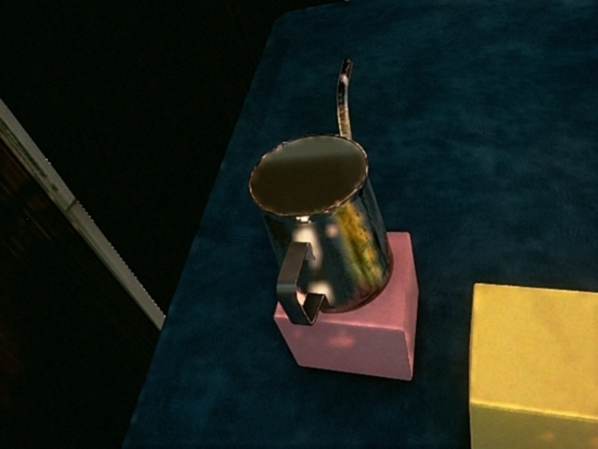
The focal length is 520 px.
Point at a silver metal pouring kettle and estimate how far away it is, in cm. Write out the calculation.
Position in the image: (323, 209)
Opposite edges: (259, 207), (370, 183)
Size in the image = √((370 - 259)² + (207 - 183)²) = 114 px
True size ≈ 5.8 cm
Depth = focal length × true size / size in the image = 520 × 5.8 / 114 = 26.5 cm
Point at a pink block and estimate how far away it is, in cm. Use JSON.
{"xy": [386, 350], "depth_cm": 30.4}
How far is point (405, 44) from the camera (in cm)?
61.2
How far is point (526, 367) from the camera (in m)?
0.249
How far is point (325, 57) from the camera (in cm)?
63.5
